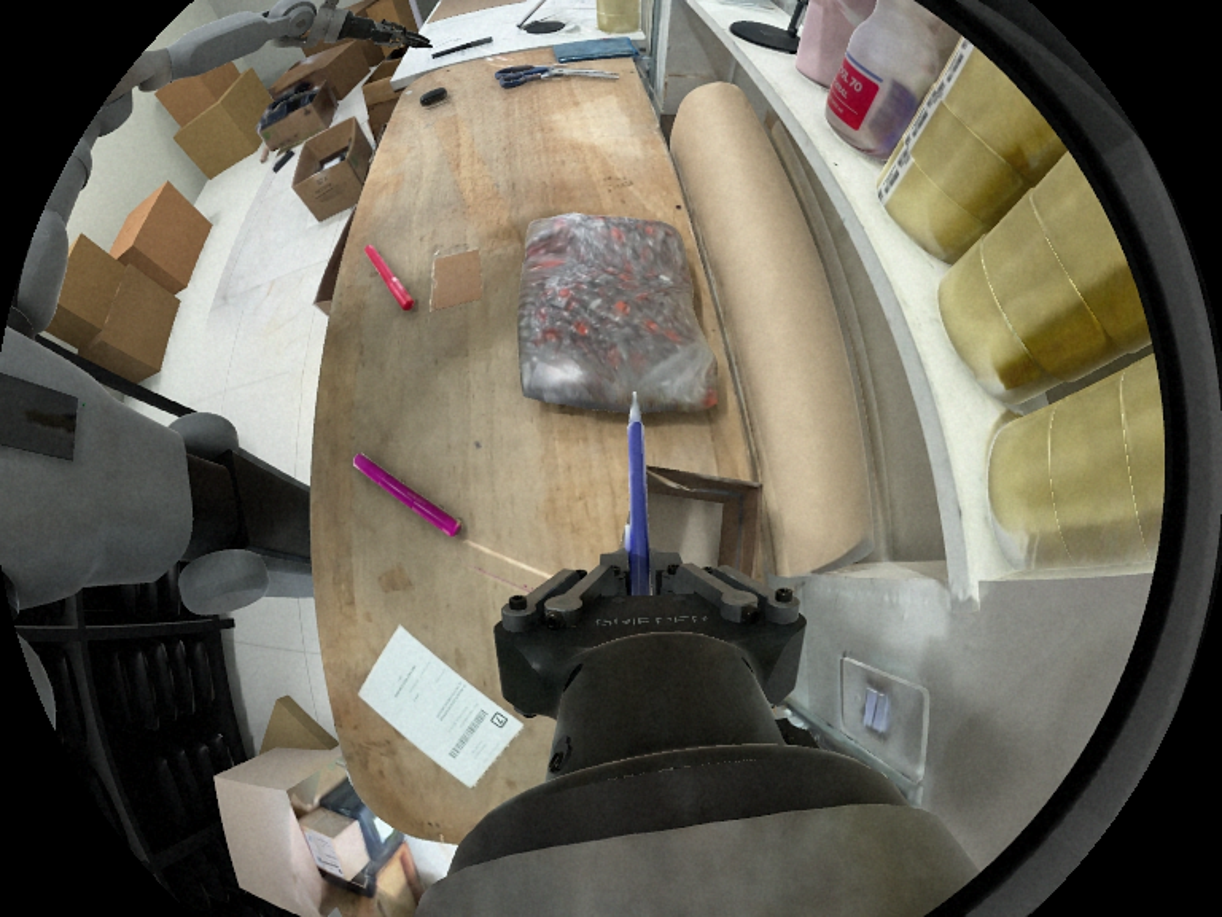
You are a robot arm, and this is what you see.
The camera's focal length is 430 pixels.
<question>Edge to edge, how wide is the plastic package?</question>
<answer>around 168 millimeters</answer>
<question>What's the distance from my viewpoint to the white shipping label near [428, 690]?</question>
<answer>around 340 millimeters</answer>
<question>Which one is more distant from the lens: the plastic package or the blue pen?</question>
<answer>the plastic package</answer>
